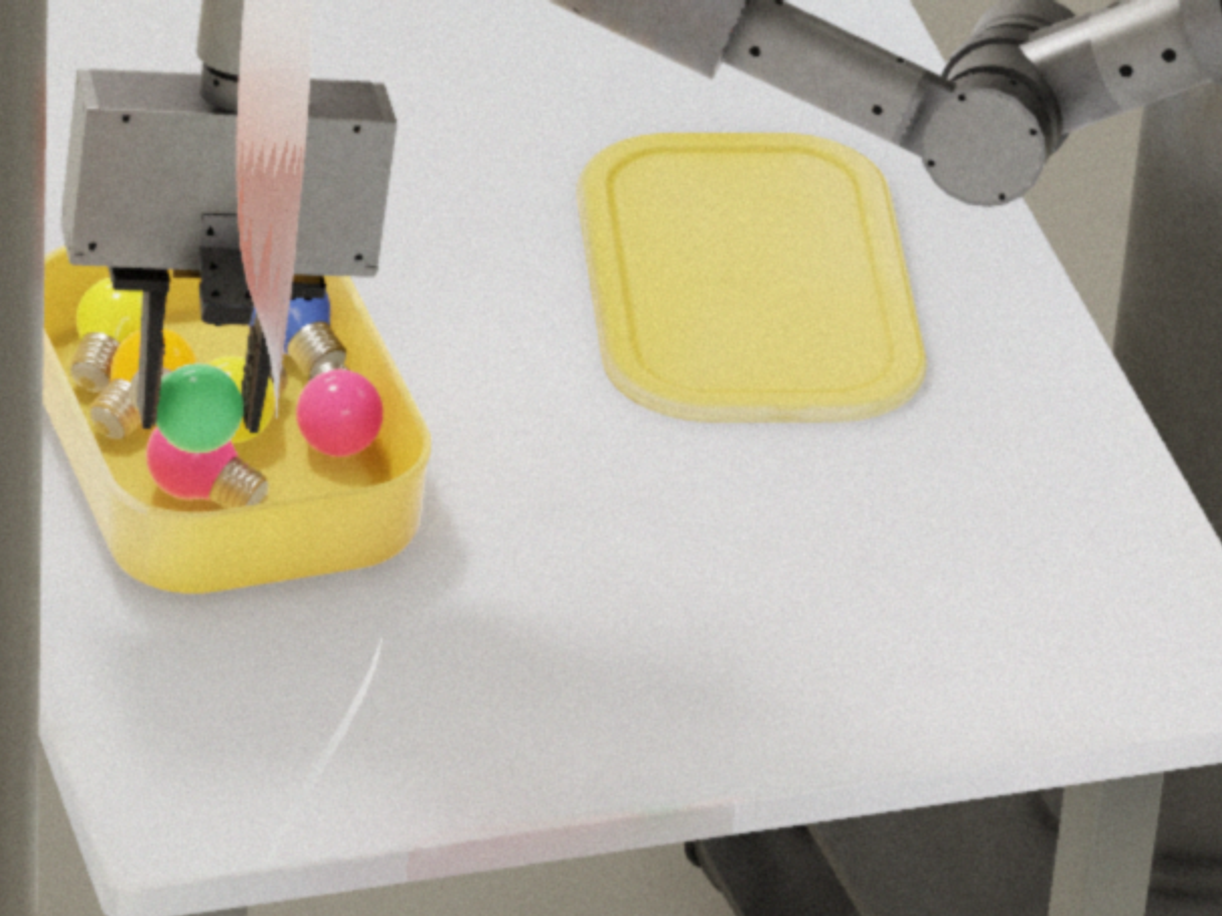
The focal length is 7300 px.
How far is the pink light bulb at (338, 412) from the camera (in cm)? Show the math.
Actual size ~ 4.3 cm
Opposite edges: (318, 450), (360, 374)
Size in the image = sqrt((360 - 318)**2 + (450 - 374)**2) = 87 px
Depth = focal length * actual size / size in the image = 7300 * 4.3 / 87 = 360.8 cm
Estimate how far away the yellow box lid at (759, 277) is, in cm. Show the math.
Actual size ~ 16.6 cm
Opposite edges: (589, 277), (909, 277)
Size in the image = 909 - 589 = 320 px
Depth = focal length * actual size / size in the image = 7300 * 16.6 / 320 = 378.7 cm
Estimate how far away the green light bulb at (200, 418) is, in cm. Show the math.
Actual size ~ 4.4 cm
Opposite edges: (200, 362), (200, 452)
Size in the image = 452 - 362 = 90 px
Depth = focal length * actual size / size in the image = 7300 * 4.4 / 90 = 356.9 cm
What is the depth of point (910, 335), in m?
3.733
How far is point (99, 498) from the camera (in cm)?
357.6
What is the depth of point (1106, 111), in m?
3.402
